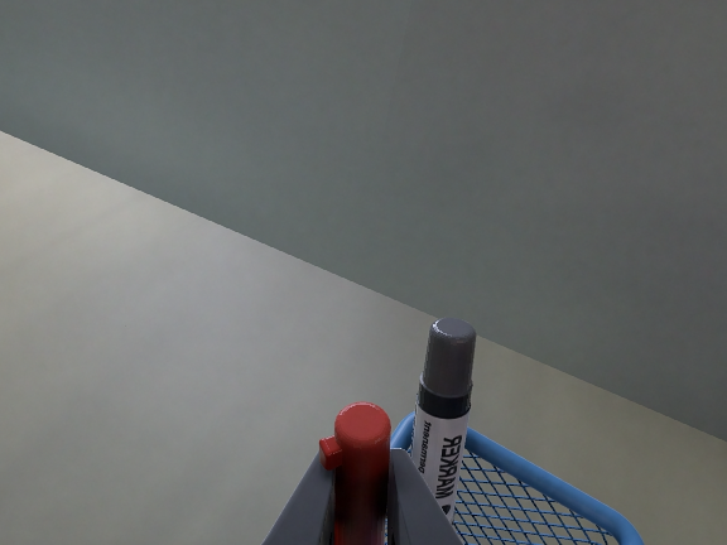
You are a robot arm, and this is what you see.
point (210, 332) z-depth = 31.3 centimeters
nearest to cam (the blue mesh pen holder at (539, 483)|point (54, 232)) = The blue mesh pen holder at (539, 483)
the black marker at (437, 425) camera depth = 14.9 centimeters
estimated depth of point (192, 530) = 22.5 centimeters
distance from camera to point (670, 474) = 29.2 centimeters
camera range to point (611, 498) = 27.3 centimeters
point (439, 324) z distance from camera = 14.4 centimeters
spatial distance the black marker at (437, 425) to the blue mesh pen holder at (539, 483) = 3.9 centimeters
